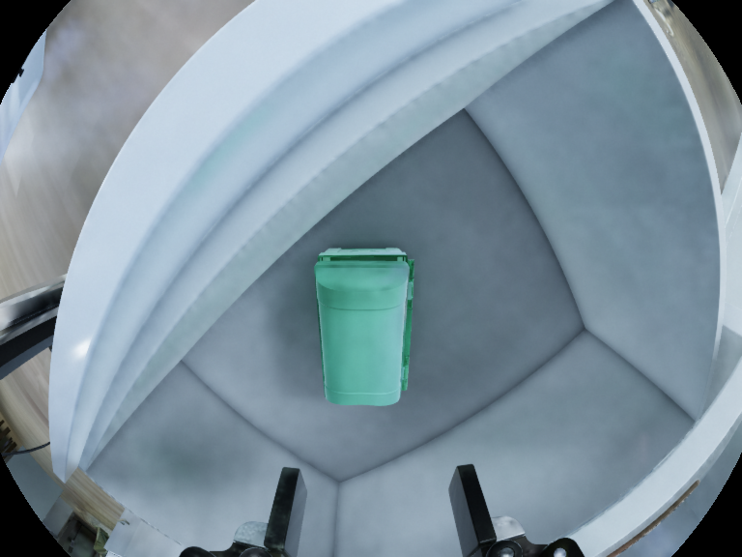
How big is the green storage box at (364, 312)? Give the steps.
True size ≈ 13.4 cm
Edge pixels: (364, 248), (364, 405)
Size in pixels = 405 − 248 = 157 px
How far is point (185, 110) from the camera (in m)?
0.03
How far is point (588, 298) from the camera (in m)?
0.26
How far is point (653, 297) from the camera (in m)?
0.14
